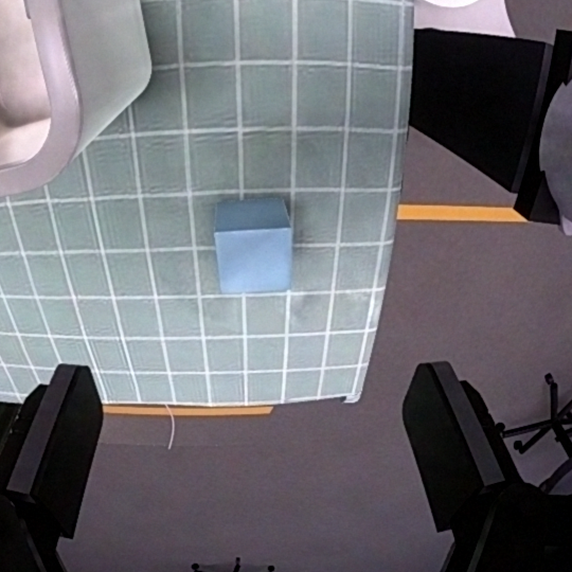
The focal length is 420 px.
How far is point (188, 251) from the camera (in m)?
0.339
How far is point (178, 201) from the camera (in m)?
0.317
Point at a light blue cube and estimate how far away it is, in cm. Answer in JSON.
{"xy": [251, 244], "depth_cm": 27.7}
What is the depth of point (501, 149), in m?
0.330
